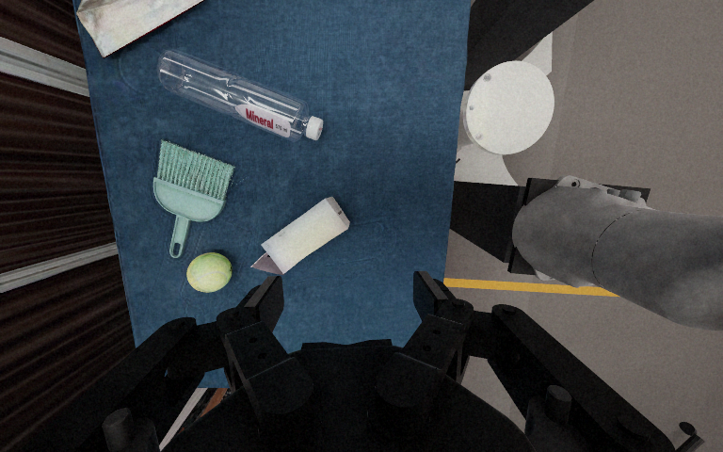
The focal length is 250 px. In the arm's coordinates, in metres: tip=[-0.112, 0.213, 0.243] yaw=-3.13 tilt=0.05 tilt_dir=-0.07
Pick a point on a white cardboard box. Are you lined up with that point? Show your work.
White cardboard box: pixel (325, 218)
Going straight down, the gripper lands at: (357, 212)
Gap right in the image ≈ -0.048 m
Gap up in the image ≈ 0.001 m
Image right, in the arm's axes = (cos(yaw), sin(yaw)) = (cos(-3.13), sin(-3.13)) = (-1.000, -0.012)
Image up, in the arm's axes = (-sin(yaw), cos(yaw)) = (0.012, -1.000)
Move = gap right × image right + gap up × image up = -0.048 × (-1.000, -0.012) + 0.001 × (0.012, -1.000) = (0.048, 0.000) m
New position = tip + move = (-0.112, 0.213) + (0.048, 0.000) = (-0.064, 0.213) m
Length of the move = √(0.048² + 0.000²) = 0.048 m
Lined up (within 0.02 m)? 0.048 ≥ 0.02, so no
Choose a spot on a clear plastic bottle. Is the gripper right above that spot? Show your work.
Clear plastic bottle: pixel (273, 112)
Going straight down, the gripper lands at: (357, 212)
Gap right in the image ≈ -0.113 m
Gap up in the image ≈ 0.153 m
Image right, in the arm's axes = (cos(yaw), sin(yaw)) = (cos(-3.13), sin(-3.13)) = (-1.000, -0.012)
Image up, in the arm's axes = (-sin(yaw), cos(yaw)) = (0.012, -1.000)
Move = gap right × image right + gap up × image up = -0.113 × (-1.000, -0.012) + 0.153 × (0.012, -1.000) = (0.115, -0.152) m
New position = tip + move = (-0.112, 0.213) + (0.115, -0.152) = (0.003, 0.061) m
Length of the move = √(0.115² + (-0.152)²) = 0.191 m
Lined up (within 0.02 m)? 0.191 ≥ 0.02, so no
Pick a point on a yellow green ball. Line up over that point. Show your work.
Yellow green ball: pixel (212, 269)
Going straight down, the gripper lands at: (357, 212)
Gap right in the image ≈ -0.236 m
Gap up in the image ≈ -0.081 m
Image right, in the arm's axes = (cos(yaw), sin(yaw)) = (cos(-3.13), sin(-3.13)) = (-1.000, -0.012)
Image up, in the arm's axes = (-sin(yaw), cos(yaw)) = (0.012, -1.000)
Move = gap right × image right + gap up × image up = -0.236 × (-1.000, -0.012) + (-0.081) × (0.012, -1.000) = (0.235, 0.084) m
New position = tip + move = (-0.112, 0.213) + (0.235, 0.084) = (0.123, 0.297) m
Length of the move = √(0.235² + 0.084²) = 0.250 m
Lined up before the move (within 0.02 m)? 0.250 ≥ 0.02, so no
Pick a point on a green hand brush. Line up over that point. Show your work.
Green hand brush: pixel (190, 205)
Going straight down, the gripper lands at: (357, 212)
Gap right in the image ≈ -0.289 m
Gap up in the image ≈ 0.017 m
Image right, in the arm's axes = (cos(yaw), sin(yaw)) = (cos(-3.13), sin(-3.13)) = (-1.000, -0.012)
Image up, in the arm's axes = (-sin(yaw), cos(yaw)) = (0.012, -1.000)
Move = gap right × image right + gap up × image up = -0.289 × (-1.000, -0.012) + 0.017 × (0.012, -1.000) = (0.289, -0.014) m
New position = tip + move = (-0.112, 0.213) + (0.289, -0.014) = (0.177, 0.199) m
Length of the move = √(0.289² + (-0.014)²) = 0.289 m
Lined up before the move (within 0.02 m)? 0.289 ≥ 0.02, so no
